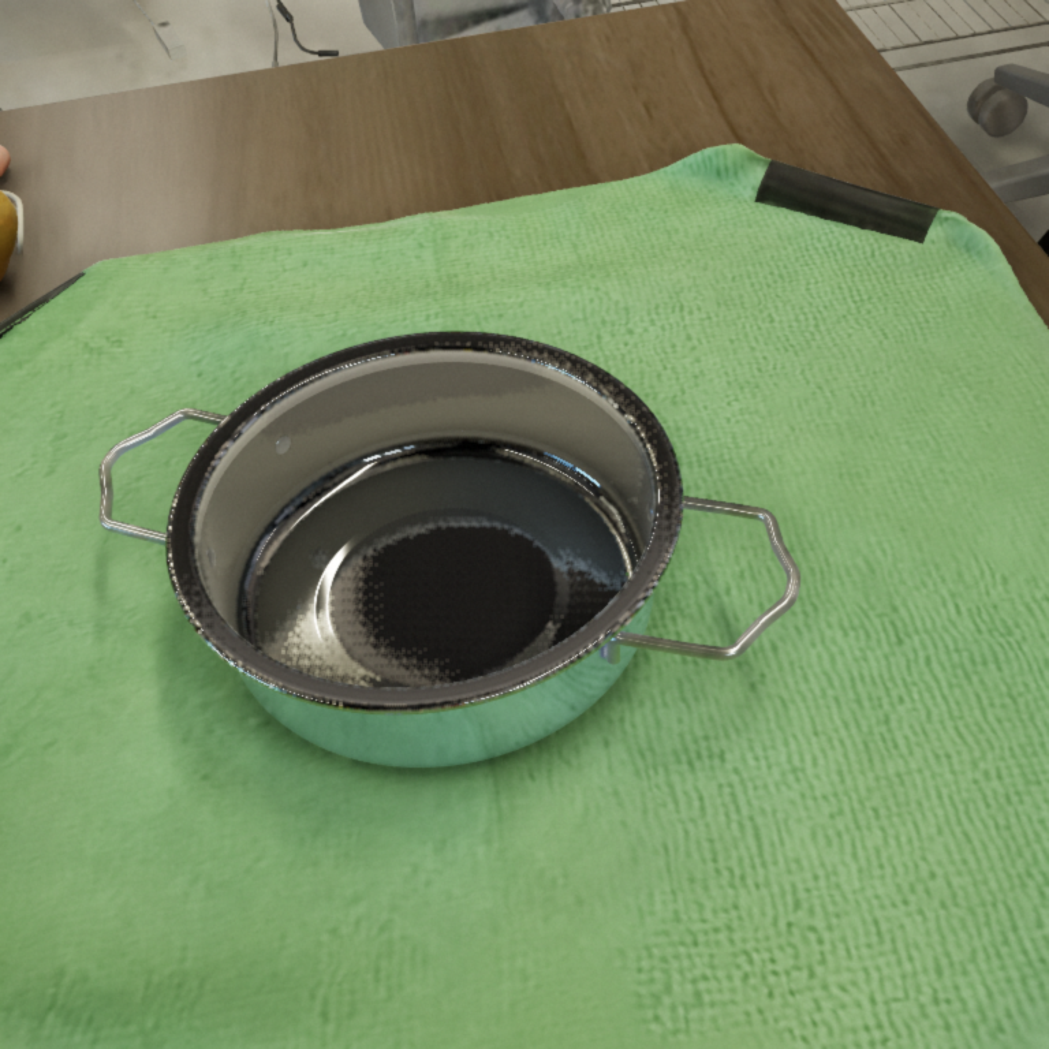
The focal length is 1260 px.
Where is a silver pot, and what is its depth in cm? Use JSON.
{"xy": [430, 499], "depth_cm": 28.3}
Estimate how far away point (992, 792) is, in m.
0.226
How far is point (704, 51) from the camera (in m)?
0.420
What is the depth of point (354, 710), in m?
0.210
